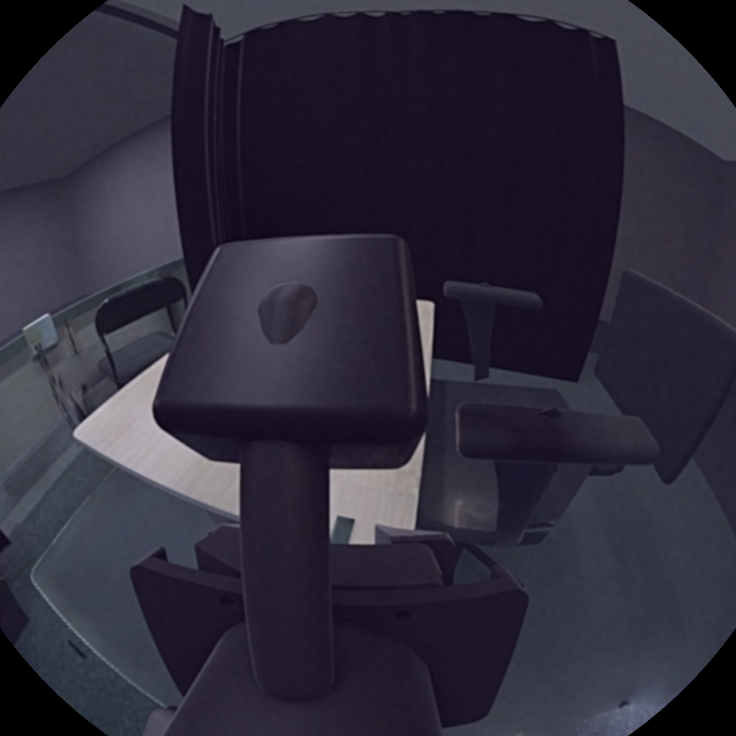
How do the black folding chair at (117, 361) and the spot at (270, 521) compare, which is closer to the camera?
The spot at (270, 521)

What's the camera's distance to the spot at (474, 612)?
52 mm

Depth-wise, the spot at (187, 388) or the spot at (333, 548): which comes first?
The spot at (187, 388)

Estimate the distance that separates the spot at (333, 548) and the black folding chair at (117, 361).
1493 mm

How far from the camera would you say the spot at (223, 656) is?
39 mm

